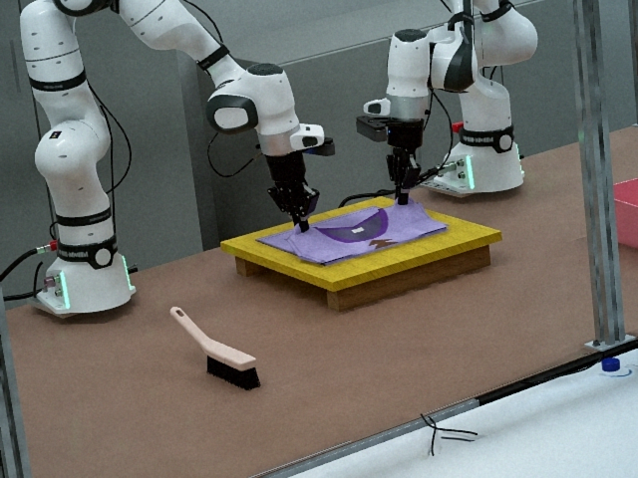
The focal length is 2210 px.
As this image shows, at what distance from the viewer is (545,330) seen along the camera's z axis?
417.6cm

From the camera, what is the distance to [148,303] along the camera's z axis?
182.01 inches

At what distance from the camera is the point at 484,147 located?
504.4cm

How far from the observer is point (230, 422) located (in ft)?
12.778

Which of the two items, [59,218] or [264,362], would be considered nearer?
[264,362]

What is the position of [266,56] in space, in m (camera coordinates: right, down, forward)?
(-0.151, -0.528, 6.384)

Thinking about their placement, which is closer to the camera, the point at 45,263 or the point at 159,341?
the point at 159,341

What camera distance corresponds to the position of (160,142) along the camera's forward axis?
6088mm

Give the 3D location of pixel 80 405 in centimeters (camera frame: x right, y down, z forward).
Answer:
(-43.9, 30.7, 406.7)

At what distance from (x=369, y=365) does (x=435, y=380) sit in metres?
0.165

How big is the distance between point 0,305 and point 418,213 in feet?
5.034

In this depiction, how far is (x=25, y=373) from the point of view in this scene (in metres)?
4.276

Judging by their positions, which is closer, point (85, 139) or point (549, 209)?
point (85, 139)

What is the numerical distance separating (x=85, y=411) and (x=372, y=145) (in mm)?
2580

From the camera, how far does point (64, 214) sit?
448.0 centimetres

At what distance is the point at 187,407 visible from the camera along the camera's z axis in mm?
3992

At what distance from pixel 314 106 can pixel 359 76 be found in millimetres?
174
